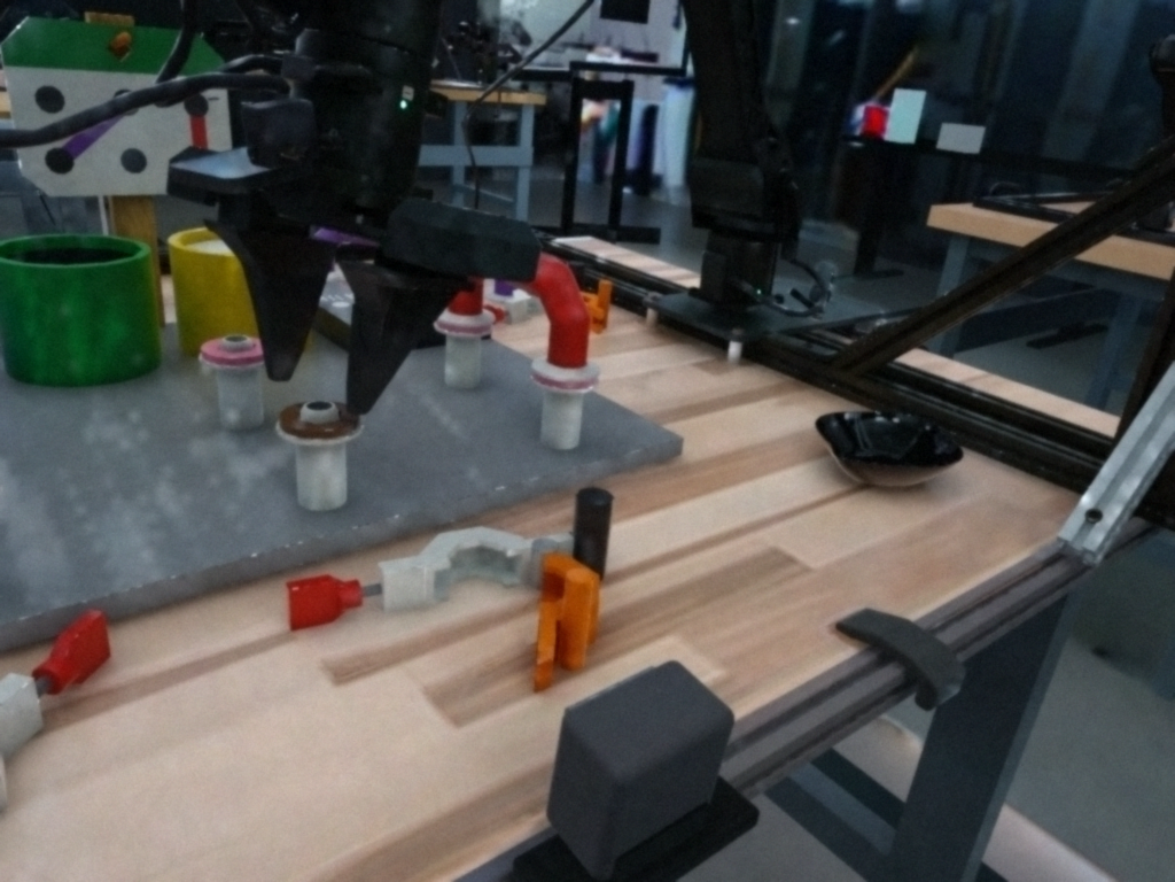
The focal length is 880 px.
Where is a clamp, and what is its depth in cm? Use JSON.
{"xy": [461, 551], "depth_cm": 41.0}
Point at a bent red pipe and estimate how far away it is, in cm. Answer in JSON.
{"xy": [565, 314], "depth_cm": 48.6}
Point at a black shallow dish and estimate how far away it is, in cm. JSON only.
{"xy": [894, 461], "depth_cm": 58.2}
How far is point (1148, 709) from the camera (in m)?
1.670
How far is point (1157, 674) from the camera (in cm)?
170.6
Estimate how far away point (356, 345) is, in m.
0.382
